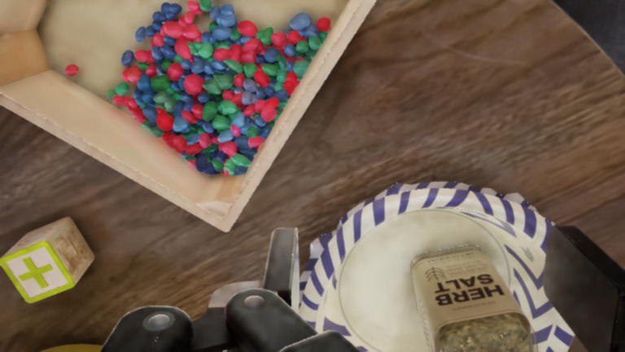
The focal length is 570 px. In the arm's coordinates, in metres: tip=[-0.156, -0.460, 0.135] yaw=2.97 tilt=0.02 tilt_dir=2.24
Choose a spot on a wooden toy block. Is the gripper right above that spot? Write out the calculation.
Wooden toy block: at (43, 248)
Spot straight below the gripper: (370, 128)
Error right in the picture ≈ -0.170 m
Error up in the picture ≈ -0.052 m
Picture right, in the arm's axes = (cos(yaw), sin(yaw)) = (cos(2.97), sin(2.97)) = (-0.985, 0.171)
Picture up, in the arm's axes = (-sin(yaw), cos(yaw)) = (-0.171, -0.985)
Move = error right × picture right + error up × picture up = -0.170 × (-0.985, 0.171) + (-0.052) × (-0.171, -0.985) = (0.176, 0.022) m
New position = tip + move = (-0.156, -0.460) + (0.176, 0.022) = (0.020, -0.438) m
Length of the move = √(0.176² + 0.022²) = 0.177 m
Lined up (within 0.02 m)? 0.177 ≥ 0.02, so no
